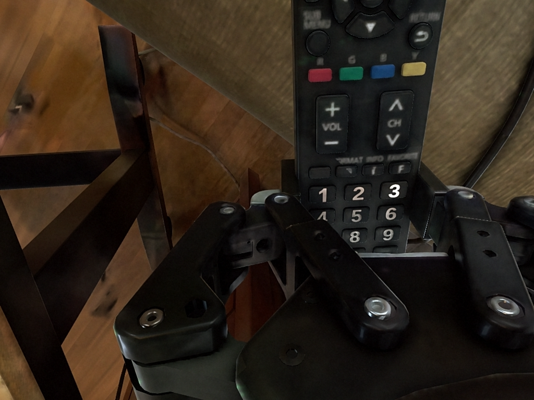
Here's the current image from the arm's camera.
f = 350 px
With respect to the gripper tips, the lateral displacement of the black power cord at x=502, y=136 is 11 cm right.
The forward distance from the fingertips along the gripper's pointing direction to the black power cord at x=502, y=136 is 6 cm.
